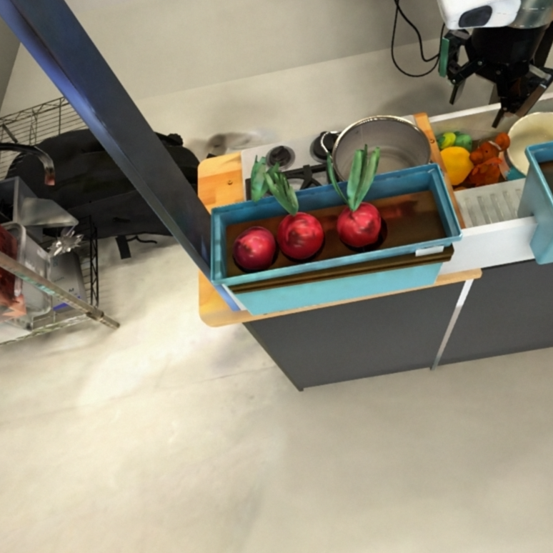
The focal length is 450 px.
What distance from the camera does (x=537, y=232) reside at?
1.645 feet

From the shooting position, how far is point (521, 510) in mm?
948

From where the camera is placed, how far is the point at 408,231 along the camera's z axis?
47.3 centimetres

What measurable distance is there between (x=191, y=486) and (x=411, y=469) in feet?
1.716

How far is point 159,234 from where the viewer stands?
1.389 meters

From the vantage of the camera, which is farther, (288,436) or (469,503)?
(288,436)

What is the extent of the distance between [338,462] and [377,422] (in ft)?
0.427

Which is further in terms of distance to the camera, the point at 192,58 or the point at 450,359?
the point at 192,58

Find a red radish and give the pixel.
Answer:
(358, 233)

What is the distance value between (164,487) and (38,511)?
1.078ft

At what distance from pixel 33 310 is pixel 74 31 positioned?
1066mm

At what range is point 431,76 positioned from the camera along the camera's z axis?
4.894ft

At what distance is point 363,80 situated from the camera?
154.7cm

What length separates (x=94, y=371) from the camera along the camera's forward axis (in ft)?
4.252

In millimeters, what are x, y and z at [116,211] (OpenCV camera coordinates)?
(-476, -197, 1364)

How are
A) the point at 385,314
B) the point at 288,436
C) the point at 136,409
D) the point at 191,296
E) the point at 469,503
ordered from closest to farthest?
1. the point at 385,314
2. the point at 469,503
3. the point at 288,436
4. the point at 136,409
5. the point at 191,296

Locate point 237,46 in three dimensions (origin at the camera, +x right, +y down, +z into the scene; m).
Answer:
(-0.153, -0.909, 1.756)

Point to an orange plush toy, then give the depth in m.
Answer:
(491, 148), 0.688 m

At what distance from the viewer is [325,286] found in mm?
515
